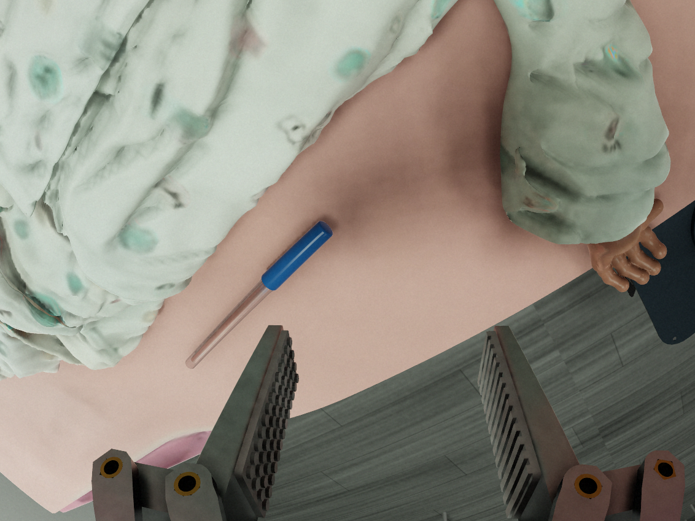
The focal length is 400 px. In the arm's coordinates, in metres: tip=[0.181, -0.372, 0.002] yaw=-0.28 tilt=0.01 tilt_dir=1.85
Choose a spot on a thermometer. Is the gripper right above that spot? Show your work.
Thermometer: pixel (232, 318)
Spot straight below the gripper: (389, 262)
Offset right in the image ≈ -0.080 m
Offset up in the image ≈ -0.027 m
Image right, in the arm's axes = (cos(yaw), sin(yaw)) = (cos(-0.28), sin(-0.28)) = (0.961, -0.276)
Image up, in the arm's axes = (-sin(yaw), cos(yaw)) = (0.276, 0.961)
Move = offset right · image right + offset up · image up = -0.080 · (0.961, -0.276) + (-0.027) · (0.276, 0.961) = (-0.084, -0.004) m
Goal = tip + move = (0.181, -0.372) + (-0.084, -0.004) = (0.097, -0.376) m
Distance to move = √((-0.084)² + (-0.004)²) = 0.084 m
Lined up (within 0.02 m)? 0.084 ≥ 0.02, so no
